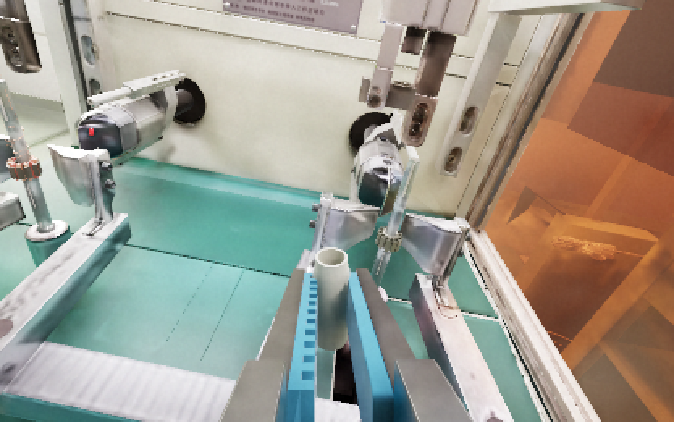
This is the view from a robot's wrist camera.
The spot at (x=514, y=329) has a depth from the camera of 32 cm.
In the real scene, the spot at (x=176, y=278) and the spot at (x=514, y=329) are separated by 33 cm, point to point.
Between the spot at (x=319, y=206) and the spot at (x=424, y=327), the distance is 12 cm.
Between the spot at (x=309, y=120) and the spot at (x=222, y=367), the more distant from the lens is the spot at (x=309, y=120).
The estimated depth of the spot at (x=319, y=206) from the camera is 22 cm.
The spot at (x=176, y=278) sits 29 cm from the camera.
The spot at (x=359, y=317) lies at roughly 7 cm from the camera.
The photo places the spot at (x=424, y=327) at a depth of 24 cm.
